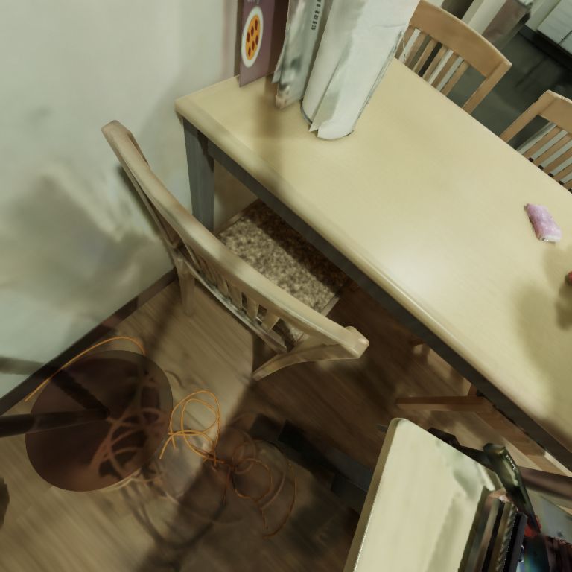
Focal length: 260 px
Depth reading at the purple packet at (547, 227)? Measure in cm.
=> around 67.9 centimetres
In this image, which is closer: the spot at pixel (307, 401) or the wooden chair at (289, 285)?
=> the wooden chair at (289, 285)
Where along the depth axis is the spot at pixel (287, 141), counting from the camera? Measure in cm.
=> around 58.8 centimetres
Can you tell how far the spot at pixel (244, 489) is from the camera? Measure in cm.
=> around 95.4 centimetres
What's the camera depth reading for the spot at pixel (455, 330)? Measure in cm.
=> around 50.0 centimetres
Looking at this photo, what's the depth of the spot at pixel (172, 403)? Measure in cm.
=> around 99.1 centimetres
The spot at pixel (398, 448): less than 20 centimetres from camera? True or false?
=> false
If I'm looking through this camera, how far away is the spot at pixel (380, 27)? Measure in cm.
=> around 44.9 centimetres
